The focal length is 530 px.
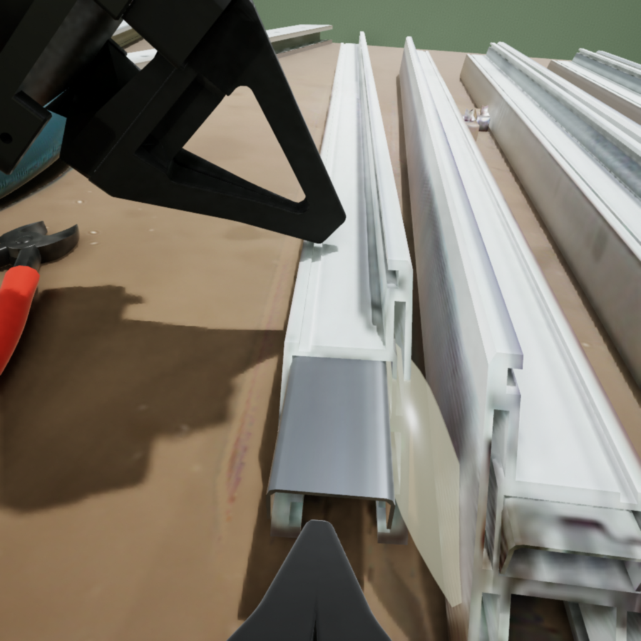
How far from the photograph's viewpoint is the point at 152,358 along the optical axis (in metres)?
0.192

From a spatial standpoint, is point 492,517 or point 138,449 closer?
point 492,517

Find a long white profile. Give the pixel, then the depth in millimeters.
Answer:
[359, 291], 171 millimeters

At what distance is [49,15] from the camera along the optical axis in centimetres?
10.6

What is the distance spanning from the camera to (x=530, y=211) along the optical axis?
336mm

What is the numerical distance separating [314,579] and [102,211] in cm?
27.6

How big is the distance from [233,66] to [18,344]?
128mm

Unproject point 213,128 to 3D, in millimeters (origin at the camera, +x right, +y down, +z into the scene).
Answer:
(-95, -171, 474)

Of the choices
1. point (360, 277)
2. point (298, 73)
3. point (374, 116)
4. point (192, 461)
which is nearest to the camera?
point (192, 461)

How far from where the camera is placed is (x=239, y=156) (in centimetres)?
40.6

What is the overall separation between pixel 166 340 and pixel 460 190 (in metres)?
0.124

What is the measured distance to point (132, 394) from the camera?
6.89 inches

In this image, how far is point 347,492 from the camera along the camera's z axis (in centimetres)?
10.7

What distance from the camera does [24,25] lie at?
0.107m

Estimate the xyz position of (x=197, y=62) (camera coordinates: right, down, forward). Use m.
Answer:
(-0.032, -0.068, 0.139)

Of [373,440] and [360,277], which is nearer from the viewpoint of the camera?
[373,440]

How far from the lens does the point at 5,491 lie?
0.141m

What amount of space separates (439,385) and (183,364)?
90mm
